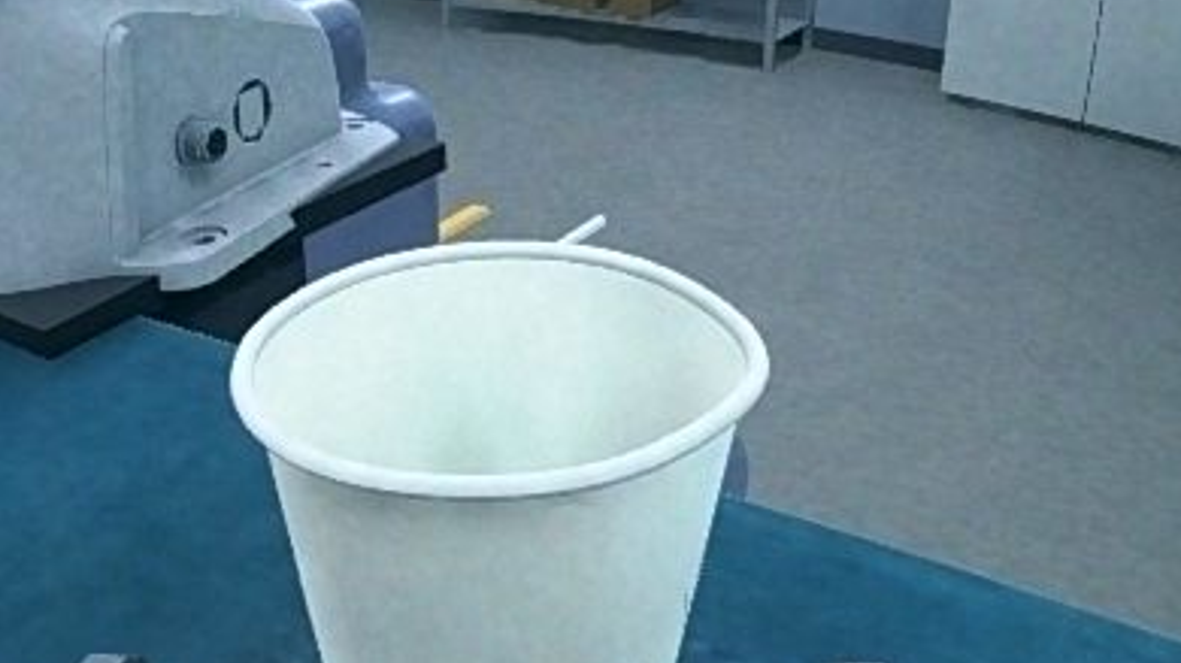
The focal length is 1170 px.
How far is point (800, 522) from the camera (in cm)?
26.3
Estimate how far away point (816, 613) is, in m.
0.236
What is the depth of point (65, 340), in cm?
33.7
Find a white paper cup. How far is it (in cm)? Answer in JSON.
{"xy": [555, 519], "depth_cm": 14.0}
